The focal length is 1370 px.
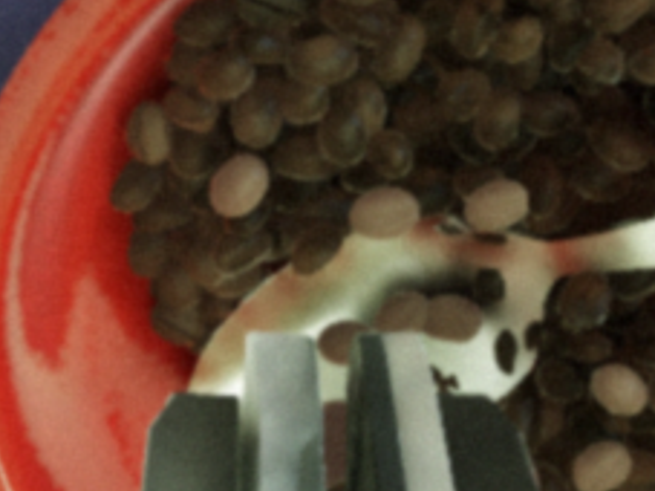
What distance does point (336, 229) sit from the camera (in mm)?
205

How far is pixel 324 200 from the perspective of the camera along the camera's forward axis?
207 millimetres

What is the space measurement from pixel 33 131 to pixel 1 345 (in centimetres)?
3.4

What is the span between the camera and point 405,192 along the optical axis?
19.5 centimetres

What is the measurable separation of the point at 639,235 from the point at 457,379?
1.79 inches

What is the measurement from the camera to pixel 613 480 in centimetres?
21.8

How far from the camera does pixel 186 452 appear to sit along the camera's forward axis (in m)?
0.108

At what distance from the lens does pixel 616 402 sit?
0.211 m

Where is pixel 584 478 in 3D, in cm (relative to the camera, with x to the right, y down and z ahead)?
(4.0, 3.6, 21.8)

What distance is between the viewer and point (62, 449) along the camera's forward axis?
205mm

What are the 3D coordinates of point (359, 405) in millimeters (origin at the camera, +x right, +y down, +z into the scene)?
(3, 13, 113)

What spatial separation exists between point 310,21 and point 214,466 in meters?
0.099

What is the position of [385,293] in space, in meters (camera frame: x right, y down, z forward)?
(0.010, 0.008, 0.229)

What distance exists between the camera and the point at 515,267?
220 millimetres

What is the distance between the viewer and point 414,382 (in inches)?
4.34
